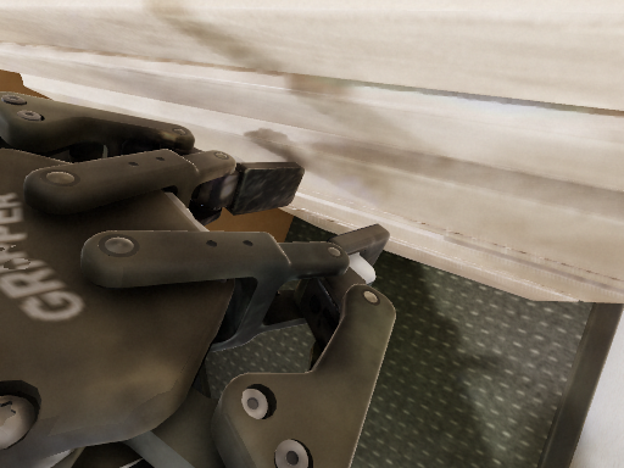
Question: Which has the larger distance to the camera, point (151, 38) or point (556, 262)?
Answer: point (556, 262)

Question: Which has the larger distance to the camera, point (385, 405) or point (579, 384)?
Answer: point (385, 405)

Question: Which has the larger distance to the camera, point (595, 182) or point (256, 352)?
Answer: point (256, 352)

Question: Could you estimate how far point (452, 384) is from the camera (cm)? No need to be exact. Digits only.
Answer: 65

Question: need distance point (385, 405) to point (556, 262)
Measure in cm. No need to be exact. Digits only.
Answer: 61

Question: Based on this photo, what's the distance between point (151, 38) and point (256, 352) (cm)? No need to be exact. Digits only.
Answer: 82

